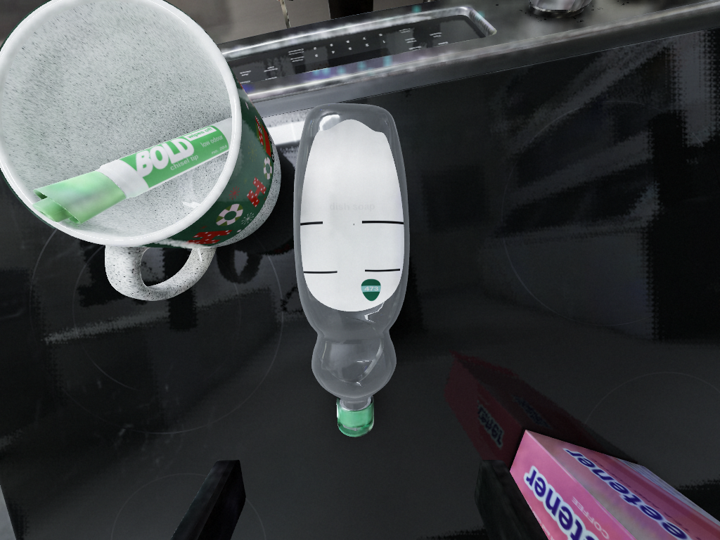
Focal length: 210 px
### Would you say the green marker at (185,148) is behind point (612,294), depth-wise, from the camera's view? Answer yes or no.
No

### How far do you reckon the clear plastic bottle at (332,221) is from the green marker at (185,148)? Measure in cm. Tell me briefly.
roughly 10.4 cm

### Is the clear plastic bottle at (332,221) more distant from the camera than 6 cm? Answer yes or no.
Yes

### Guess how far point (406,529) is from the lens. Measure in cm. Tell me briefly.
20.8 cm from the camera.

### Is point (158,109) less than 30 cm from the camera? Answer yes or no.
Yes

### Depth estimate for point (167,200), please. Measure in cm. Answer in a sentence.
That's 17.5 cm.

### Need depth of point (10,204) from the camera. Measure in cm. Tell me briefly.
Maybe 19.1 cm.

